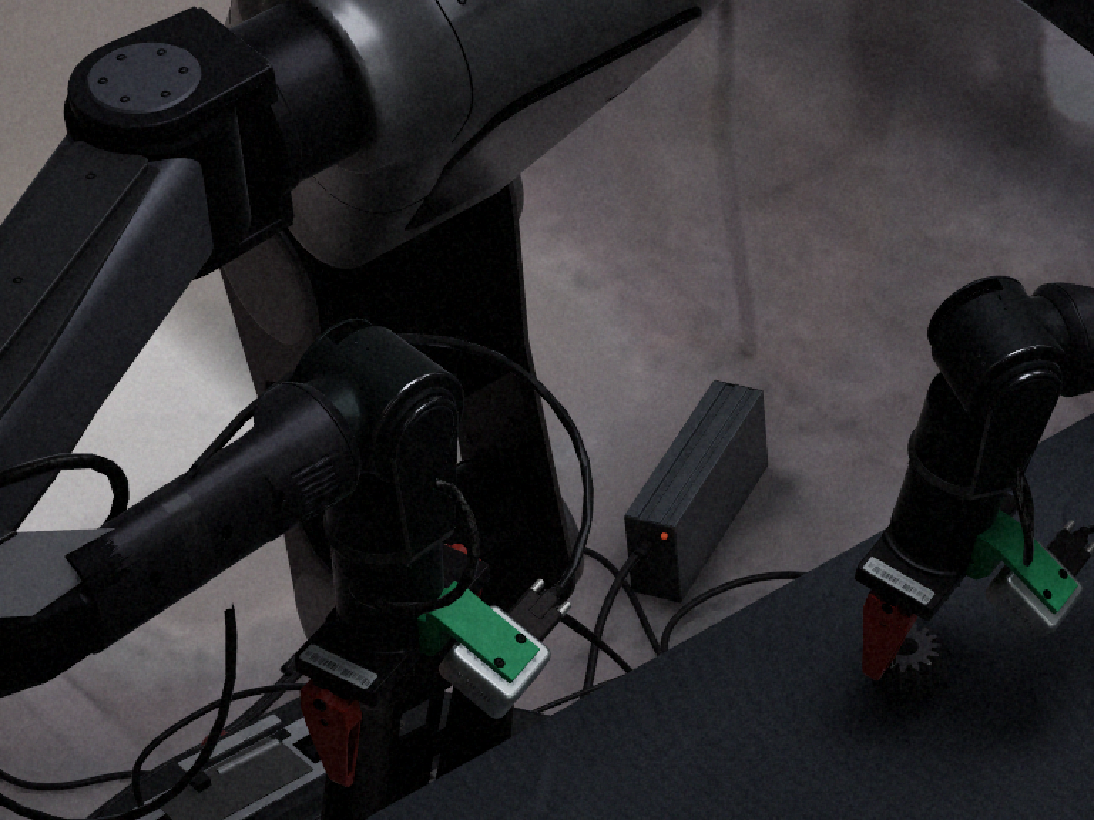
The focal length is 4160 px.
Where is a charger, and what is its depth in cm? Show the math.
Pixel: (668, 511)
Edge pixels: (633, 590), (759, 390)
Size in the image = sqrt((759 - 633)^2 + (590 - 390)^2) = 236 px
Actual size ≈ 23.7 cm
Distance from the camera = focal length * actual size / size in the image = 4160 * 23.7 / 236 = 417.8 cm
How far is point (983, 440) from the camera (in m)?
2.269
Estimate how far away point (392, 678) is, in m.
2.126
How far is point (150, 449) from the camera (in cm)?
417.1
